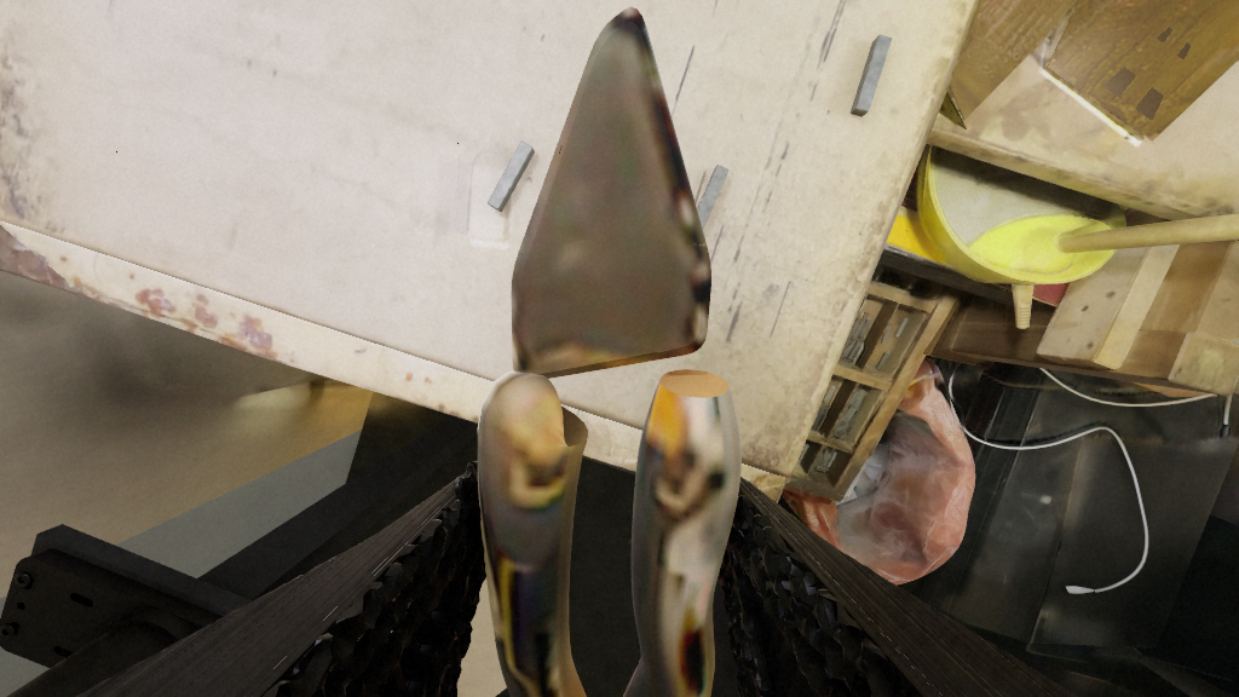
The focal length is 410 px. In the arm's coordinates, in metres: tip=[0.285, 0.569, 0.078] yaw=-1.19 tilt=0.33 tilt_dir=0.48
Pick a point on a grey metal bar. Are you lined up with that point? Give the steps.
Grey metal bar: pixel (864, 84)
Going straight down, the gripper lands at: (612, 424)
Gap right in the picture ≈ 0.077 m
Gap up in the picture ≈ 0.117 m
Picture right, in the arm's axes = (cos(yaw), sin(yaw)) = (cos(-1.19), sin(-1.19)) = (0.372, -0.928)
Picture up, in the arm's axes = (-sin(yaw), cos(yaw)) = (0.928, 0.372)
Move = gap right × picture right + gap up × picture up = 0.077 × (0.372, -0.928) + 0.117 × (0.928, 0.372) = (0.137, -0.028) m
Target = tip + move = (0.285, 0.569) + (0.137, -0.028) = (0.422, 0.541) m
Length of the move = √(0.137² + (-0.028)²) = 0.140 m
Lined up (within 0.02 m)? 0.140 ≥ 0.02, so no
